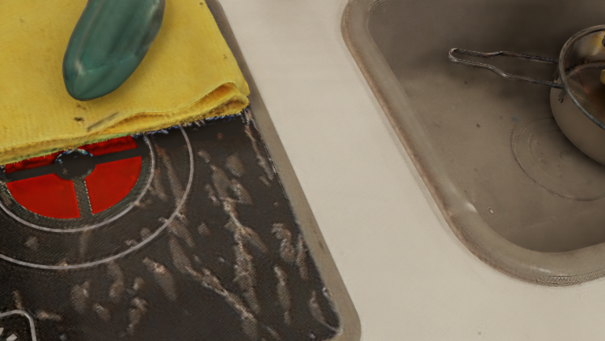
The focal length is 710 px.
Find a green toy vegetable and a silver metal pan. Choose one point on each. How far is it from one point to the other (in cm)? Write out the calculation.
Green toy vegetable: at (94, 49), depth ≈ 27.2 cm
Silver metal pan: at (584, 66), depth ≈ 44.0 cm
Offset in the image plane ≈ 25.5 cm
Depth offset = 44.0 − 27.2 = 16.8 cm
Straight-line distance = √(offset in the image plane² + depth offset²) = √(25.5² + 16.8²) = 30.5 cm
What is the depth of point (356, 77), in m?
0.327
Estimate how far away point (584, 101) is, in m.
0.424
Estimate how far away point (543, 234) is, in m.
0.364
